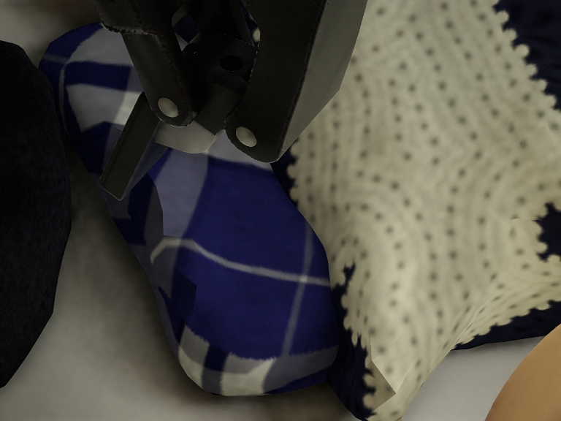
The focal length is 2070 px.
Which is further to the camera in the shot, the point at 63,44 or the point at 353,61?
the point at 63,44

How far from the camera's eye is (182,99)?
444 mm

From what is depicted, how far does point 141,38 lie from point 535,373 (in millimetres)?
149

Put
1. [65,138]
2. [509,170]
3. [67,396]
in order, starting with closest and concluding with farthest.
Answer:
1. [509,170]
2. [67,396]
3. [65,138]

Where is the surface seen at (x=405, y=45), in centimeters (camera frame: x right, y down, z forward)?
(3.1, -4.1, 51.7)

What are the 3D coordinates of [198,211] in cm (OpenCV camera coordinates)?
(-2.1, 0.0, 52.8)

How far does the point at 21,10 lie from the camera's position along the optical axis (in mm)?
590

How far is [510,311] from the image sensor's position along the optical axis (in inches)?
20.60

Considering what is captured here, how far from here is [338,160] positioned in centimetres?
51.7

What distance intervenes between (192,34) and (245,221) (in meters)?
0.056

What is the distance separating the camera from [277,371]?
1.694 ft

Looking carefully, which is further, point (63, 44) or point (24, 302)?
point (63, 44)

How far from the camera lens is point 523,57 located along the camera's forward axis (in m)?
0.507

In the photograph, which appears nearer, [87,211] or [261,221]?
[261,221]

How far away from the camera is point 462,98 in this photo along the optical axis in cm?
51.0

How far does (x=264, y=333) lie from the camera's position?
515mm

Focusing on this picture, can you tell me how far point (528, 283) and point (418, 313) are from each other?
32 mm

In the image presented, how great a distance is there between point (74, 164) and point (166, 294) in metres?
0.061

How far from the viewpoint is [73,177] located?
566 millimetres

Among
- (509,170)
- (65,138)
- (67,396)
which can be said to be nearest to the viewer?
(509,170)

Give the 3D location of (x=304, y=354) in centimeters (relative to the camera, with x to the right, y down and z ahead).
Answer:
(0.6, 3.6, 51.6)

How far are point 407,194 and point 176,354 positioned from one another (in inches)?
2.87
